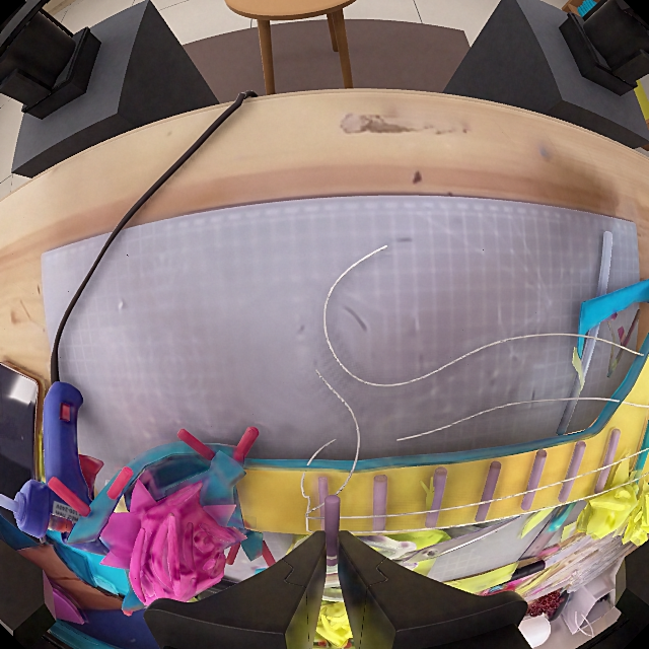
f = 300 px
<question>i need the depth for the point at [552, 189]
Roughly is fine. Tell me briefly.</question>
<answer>That's 14 centimeters.</answer>
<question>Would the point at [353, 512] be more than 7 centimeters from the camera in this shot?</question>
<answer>yep</answer>
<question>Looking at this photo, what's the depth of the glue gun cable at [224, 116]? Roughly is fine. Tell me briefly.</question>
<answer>The glue gun cable at [224, 116] sits about 13 centimeters away.</answer>
